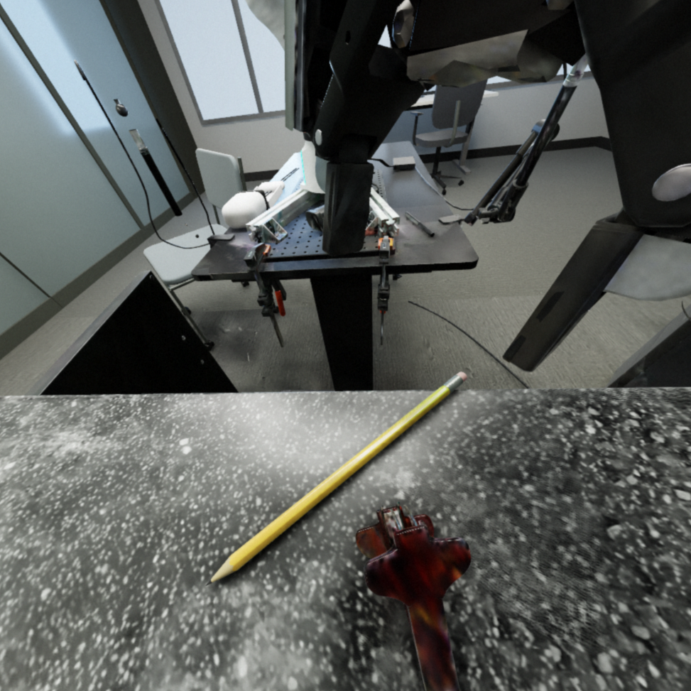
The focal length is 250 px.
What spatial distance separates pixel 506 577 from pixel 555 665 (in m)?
0.026

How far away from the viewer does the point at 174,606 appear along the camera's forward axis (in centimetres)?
11.6

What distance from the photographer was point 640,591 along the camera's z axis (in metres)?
0.111

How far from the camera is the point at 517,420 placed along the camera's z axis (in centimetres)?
16.6

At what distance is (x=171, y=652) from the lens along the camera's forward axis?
0.349 feet

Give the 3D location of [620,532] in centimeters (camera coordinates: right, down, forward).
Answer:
(13.2, 9.0, 12.5)

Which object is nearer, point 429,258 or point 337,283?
point 429,258

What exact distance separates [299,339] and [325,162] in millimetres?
1396

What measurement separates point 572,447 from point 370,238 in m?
0.511

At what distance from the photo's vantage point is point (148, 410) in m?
0.191

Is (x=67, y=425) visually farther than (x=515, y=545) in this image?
Yes

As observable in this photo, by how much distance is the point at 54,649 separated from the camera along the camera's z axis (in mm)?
109

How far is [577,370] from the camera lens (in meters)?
1.190

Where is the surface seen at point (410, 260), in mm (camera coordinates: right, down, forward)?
(127, -168, 505)

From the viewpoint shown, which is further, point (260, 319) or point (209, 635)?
point (260, 319)

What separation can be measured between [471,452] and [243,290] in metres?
1.984

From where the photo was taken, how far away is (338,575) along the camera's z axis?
120mm
